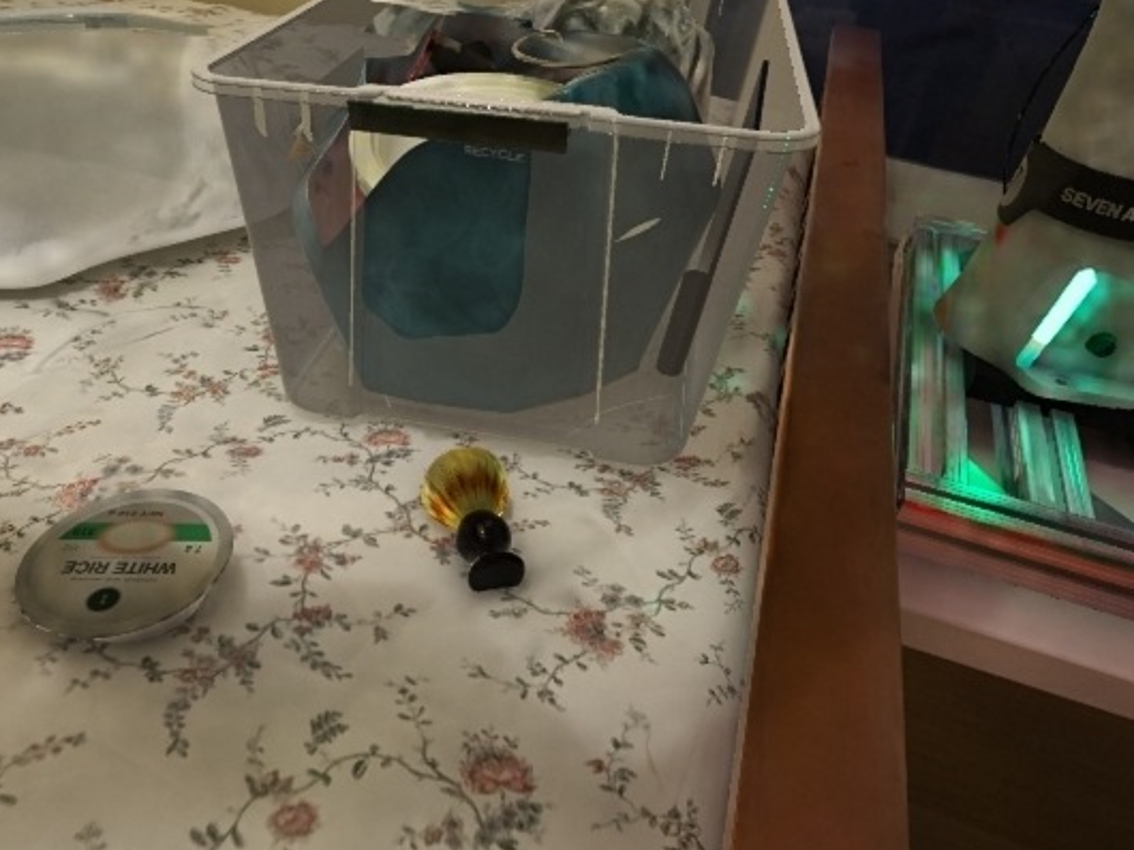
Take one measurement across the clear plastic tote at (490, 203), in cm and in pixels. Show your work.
True size ~ 34.1 cm
Opposite edges: (235, 180), (765, 228)
Size in the image = sqrt((765 - 235)**2 + (228 - 180)**2) = 532 px
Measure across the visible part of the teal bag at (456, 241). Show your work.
True size ~ 11.1 cm
Opposite edges: (363, 235), (524, 246)
Size in the image = sqrt((524 - 363)**2 + (246 - 235)**2) = 161 px
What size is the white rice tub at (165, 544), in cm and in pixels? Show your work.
True size ~ 12.4 cm
Opposite edges: (19, 565), (226, 565)
Size in the image = 226 - 19 = 207 px
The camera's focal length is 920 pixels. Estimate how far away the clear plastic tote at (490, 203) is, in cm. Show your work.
Distance from the camera = focal length * true size / size in the image = 920 * 34.1 / 532 = 59.0 cm
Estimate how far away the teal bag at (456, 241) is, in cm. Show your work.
Distance from the camera = focal length * true size / size in the image = 920 * 11.1 / 161 = 63.4 cm
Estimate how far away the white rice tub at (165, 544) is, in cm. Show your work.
Distance from the camera = focal length * true size / size in the image = 920 * 12.4 / 207 = 55.1 cm
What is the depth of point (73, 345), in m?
0.80
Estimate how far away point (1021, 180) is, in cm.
64.5
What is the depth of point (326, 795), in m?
0.46
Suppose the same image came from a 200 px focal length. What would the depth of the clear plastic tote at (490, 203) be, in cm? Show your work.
Distance from the camera = focal length * true size / size in the image = 200 * 34.1 / 532 = 12.8 cm
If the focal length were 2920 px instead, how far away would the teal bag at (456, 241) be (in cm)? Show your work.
Distance from the camera = focal length * true size / size in the image = 2920 * 11.1 / 161 = 201.3 cm
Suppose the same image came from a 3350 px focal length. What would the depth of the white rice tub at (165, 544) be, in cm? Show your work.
Distance from the camera = focal length * true size / size in the image = 3350 * 12.4 / 207 = 200.7 cm
